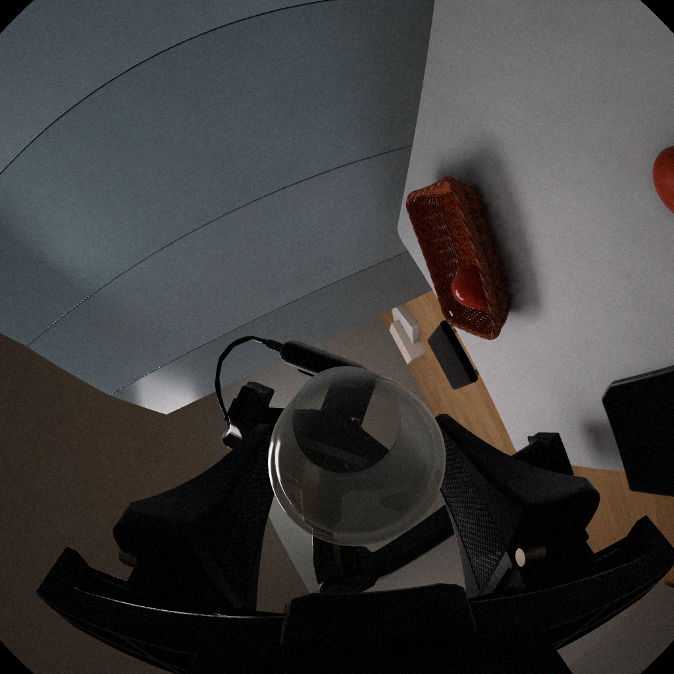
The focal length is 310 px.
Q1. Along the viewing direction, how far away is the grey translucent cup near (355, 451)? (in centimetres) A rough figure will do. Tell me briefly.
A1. 9 cm.

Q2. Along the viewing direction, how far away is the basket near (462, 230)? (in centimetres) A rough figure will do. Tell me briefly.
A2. 54 cm.

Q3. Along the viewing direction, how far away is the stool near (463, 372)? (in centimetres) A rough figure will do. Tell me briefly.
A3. 160 cm.

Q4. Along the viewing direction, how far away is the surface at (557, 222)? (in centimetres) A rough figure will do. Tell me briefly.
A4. 32 cm.

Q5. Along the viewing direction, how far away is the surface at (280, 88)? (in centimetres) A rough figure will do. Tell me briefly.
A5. 44 cm.

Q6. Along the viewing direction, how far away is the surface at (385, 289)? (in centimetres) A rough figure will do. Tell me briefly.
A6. 120 cm.

